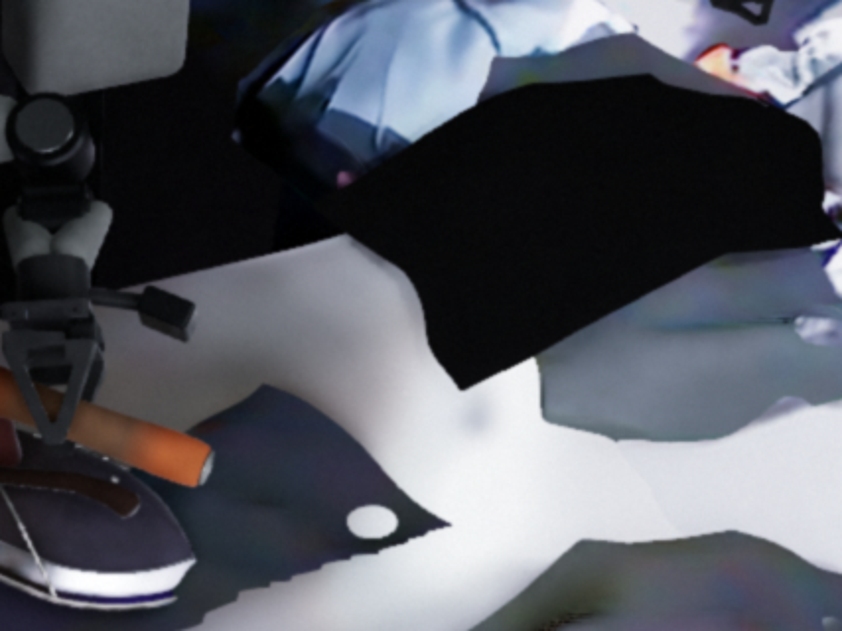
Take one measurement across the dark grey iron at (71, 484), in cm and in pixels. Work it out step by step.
Actual size ≈ 15.8 cm
Edge pixels: (31, 594), (101, 406)
Size in pixels = √((101 − 31)² + (594 − 406)²) = 201 px
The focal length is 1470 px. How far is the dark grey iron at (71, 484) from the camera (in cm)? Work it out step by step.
Distance from the camera = focal length × actual size ÷ size in pixels = 1470 × 15.8 ÷ 201 = 115.6 cm
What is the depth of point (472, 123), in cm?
161.4
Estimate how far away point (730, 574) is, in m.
1.216
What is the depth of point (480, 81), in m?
1.696
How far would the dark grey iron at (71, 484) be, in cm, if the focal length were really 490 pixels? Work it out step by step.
Distance from the camera = focal length × actual size ÷ size in pixels = 490 × 15.8 ÷ 201 = 38.5 cm
